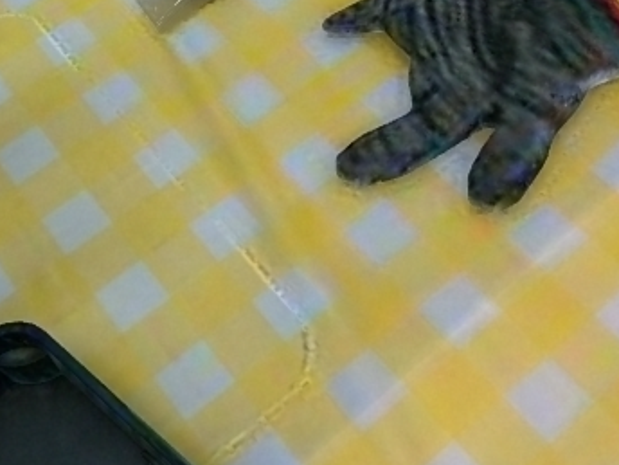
What's the depth to the dark grey glove @ column 520, row 80? Measure in mm. Number only.
473
What's the depth of the spot at pixel column 20, row 233 in this frame? Measure in mm. Number only.
493
How far is the spot at pixel column 589, row 35 from where the picture was taken? Measure in mm. Number only.
482
which is nearer, the spot at pixel column 296, row 426 or the spot at pixel column 164, row 202
spot at pixel column 296, row 426
Of the two, the spot at pixel column 108, row 462 and the spot at pixel column 184, row 177, which is closest to the camera?
spot at pixel column 108, row 462
